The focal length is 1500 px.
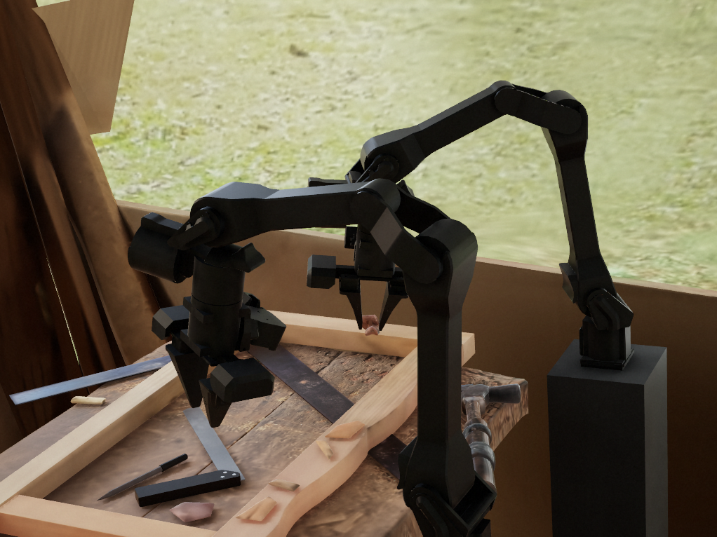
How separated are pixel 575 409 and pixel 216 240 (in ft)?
2.441

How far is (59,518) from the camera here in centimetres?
175.5

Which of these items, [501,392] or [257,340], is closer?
[257,340]

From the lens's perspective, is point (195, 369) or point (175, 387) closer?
point (195, 369)

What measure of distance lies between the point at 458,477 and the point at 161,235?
41.8 cm

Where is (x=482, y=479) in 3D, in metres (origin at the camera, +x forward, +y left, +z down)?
(1.629, -0.135, 0.230)

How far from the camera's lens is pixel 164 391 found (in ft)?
6.894

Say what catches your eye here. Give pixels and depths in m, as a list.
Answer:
- try square (225, 467): 1.911 m

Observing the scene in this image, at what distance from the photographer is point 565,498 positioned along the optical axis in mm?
2189

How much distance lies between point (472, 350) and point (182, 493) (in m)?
0.546

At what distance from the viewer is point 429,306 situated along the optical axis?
4.958 feet

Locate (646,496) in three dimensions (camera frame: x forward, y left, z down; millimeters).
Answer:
(2140, -412, 326)

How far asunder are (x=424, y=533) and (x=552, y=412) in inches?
23.93

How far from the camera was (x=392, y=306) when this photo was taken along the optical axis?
2094 millimetres

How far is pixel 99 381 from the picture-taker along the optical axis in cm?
222.1

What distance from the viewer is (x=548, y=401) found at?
2.146 m

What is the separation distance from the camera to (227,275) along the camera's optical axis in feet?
5.313

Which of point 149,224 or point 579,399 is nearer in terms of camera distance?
point 149,224
